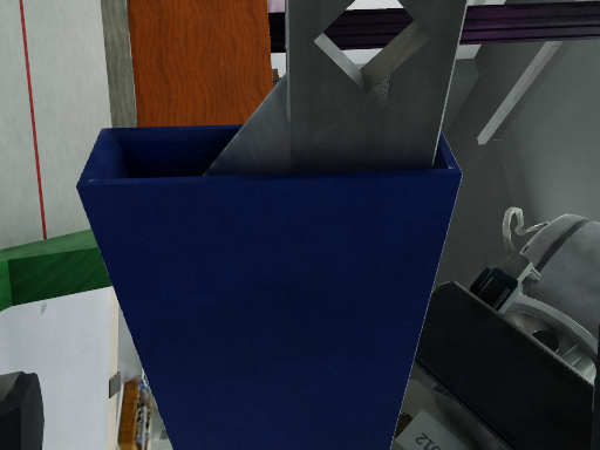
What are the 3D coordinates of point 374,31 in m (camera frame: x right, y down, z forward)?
(0.209, -0.545, 1.447)

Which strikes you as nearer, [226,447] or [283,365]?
[283,365]

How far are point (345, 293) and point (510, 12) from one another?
1.667 metres

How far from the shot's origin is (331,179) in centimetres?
6.6

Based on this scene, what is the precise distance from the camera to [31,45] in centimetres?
19.7

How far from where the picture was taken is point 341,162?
6.8 centimetres

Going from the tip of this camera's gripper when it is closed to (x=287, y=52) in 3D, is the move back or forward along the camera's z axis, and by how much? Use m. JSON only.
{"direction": "back", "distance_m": 0.023}

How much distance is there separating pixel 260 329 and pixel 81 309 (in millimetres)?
413

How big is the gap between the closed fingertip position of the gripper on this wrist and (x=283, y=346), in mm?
13

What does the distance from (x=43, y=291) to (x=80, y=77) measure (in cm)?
15.1

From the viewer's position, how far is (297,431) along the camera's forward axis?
0.112 m

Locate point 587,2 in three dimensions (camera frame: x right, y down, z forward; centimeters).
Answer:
(85.8, -66.2, 153.6)

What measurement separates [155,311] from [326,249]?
30 millimetres

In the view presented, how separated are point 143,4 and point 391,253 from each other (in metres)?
0.408

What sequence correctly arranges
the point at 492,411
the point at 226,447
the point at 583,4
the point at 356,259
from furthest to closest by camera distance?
the point at 583,4 > the point at 492,411 > the point at 226,447 > the point at 356,259

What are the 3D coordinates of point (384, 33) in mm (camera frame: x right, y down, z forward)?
(243, -547, 1472)

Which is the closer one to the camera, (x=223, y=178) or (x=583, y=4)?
(x=223, y=178)

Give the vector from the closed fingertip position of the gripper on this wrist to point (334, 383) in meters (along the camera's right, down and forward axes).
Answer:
(0.006, 0.000, 0.018)

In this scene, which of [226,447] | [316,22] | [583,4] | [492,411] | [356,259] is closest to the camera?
[316,22]

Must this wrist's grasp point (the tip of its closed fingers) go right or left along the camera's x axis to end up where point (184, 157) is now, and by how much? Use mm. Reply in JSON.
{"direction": "left", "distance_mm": 18}

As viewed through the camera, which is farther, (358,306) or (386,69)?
(358,306)

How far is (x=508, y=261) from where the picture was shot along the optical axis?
0.179m

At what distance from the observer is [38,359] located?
360mm

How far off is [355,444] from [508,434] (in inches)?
2.20

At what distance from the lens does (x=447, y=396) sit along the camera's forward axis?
243 millimetres

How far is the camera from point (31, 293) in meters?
0.134

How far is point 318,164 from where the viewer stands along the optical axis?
68mm
